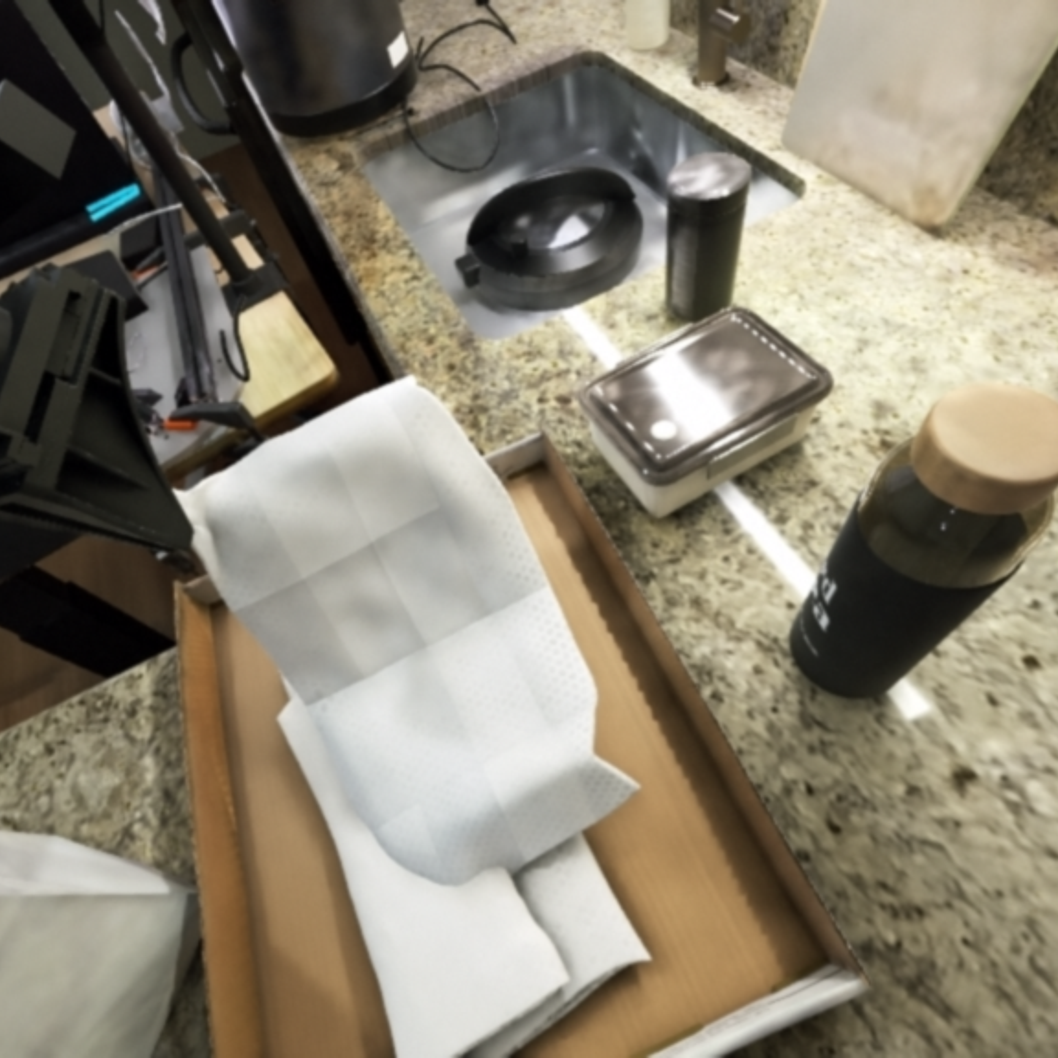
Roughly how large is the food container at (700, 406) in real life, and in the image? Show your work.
Actual size ≈ 16.9 cm
Edges: (605, 459), (800, 349)
Apparent size = √((800 − 605)² + (459 − 349)²) = 224 px
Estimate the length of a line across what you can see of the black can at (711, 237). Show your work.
Actual size ≈ 6.3 cm
Edges: (667, 236), (741, 238)
Apparent size = √((741 − 667)² + (238 − 236)²) = 74 px
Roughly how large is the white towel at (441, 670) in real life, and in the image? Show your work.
Actual size ≈ 28.2 cm
Edges: (293, 431), (552, 848)
Apparent size = √((552 − 293)² + (848 − 431)²) = 491 px
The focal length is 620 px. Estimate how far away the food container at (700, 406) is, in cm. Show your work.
Depth = focal length × actual size ÷ apparent size = 620 × 16.9 ÷ 224 = 46.8 cm
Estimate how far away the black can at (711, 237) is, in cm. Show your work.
Depth = focal length × actual size ÷ apparent size = 620 × 6.3 ÷ 74 = 52.8 cm
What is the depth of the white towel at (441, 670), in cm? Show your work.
Depth = focal length × actual size ÷ apparent size = 620 × 28.2 ÷ 491 = 35.6 cm
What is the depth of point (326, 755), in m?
0.422
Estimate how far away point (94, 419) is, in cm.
28.0
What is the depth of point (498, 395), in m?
0.602
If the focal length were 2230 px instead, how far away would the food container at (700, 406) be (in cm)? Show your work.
Depth = focal length × actual size ÷ apparent size = 2230 × 16.9 ÷ 224 = 168.2 cm
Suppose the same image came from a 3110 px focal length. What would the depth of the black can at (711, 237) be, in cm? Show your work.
Depth = focal length × actual size ÷ apparent size = 3110 × 6.3 ÷ 74 = 264.8 cm
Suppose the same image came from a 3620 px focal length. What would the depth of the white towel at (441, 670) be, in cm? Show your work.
Depth = focal length × actual size ÷ apparent size = 3620 × 28.2 ÷ 491 = 207.9 cm
